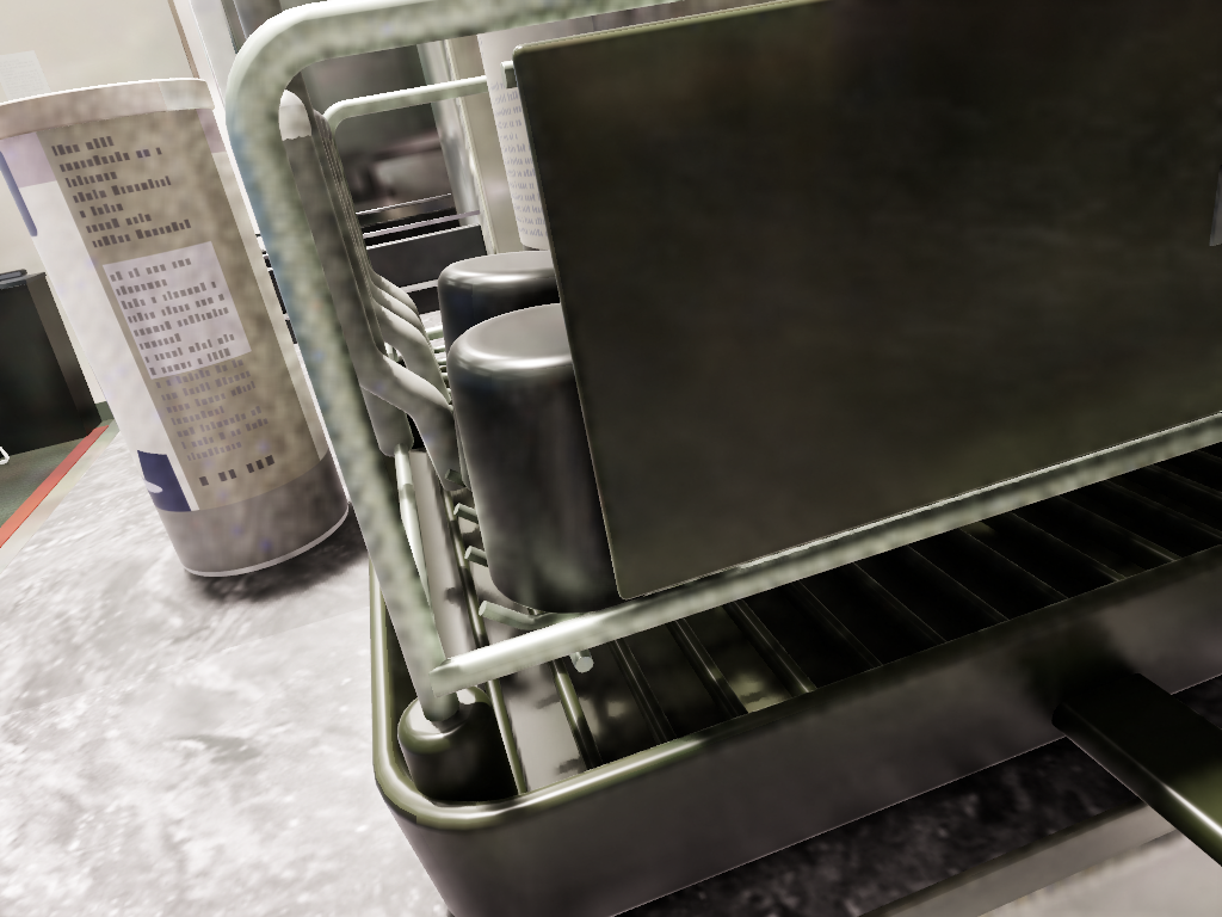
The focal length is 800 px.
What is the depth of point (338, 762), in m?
0.220
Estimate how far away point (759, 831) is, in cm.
16.3
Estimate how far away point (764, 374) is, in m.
0.137
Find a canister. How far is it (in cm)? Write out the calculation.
Position in the image: (209, 302)
Endpoints: (99, 120), (255, 570)
Apparent size = sqrt((255 - 99)**2 + (570 - 120)**2) = 476 px
Real size ~ 17.2 cm
Depth = focal length * real size / apparent size = 800 * 17.2 / 476 = 28.9 cm
